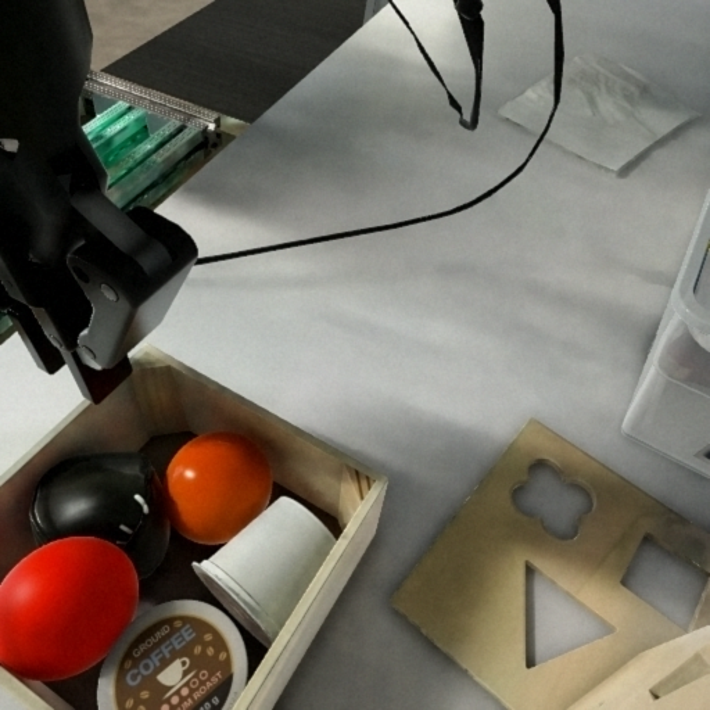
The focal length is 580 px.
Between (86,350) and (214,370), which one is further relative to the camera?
(214,370)

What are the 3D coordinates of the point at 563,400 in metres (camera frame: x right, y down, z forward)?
(0.125, 0.027, 0.348)

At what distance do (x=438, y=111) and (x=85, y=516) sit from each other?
1.534 ft

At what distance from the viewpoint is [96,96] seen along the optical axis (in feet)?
2.25

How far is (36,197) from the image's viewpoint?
0.15m

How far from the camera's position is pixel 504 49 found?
0.64 meters

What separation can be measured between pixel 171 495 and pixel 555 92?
0.27m

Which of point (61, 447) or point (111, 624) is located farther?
point (61, 447)

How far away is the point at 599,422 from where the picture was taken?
0.34 meters

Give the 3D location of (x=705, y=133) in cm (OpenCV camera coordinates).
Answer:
(33.3, -21.0, 55.5)

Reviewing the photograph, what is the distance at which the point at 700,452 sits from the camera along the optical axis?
307mm

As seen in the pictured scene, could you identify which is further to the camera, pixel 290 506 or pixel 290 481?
pixel 290 481

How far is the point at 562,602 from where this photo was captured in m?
0.28

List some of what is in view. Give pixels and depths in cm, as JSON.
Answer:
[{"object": "toy orange", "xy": [212, 487], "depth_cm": 24.2}, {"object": "red ball", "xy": [64, 627], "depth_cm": 19.0}, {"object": "crinkled rectangular sheet", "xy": [587, 125], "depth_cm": 54.1}]

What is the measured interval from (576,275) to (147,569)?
1.096 ft

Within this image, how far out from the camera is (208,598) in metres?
0.26

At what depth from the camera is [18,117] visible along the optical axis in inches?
5.28

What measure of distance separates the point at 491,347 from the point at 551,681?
188mm
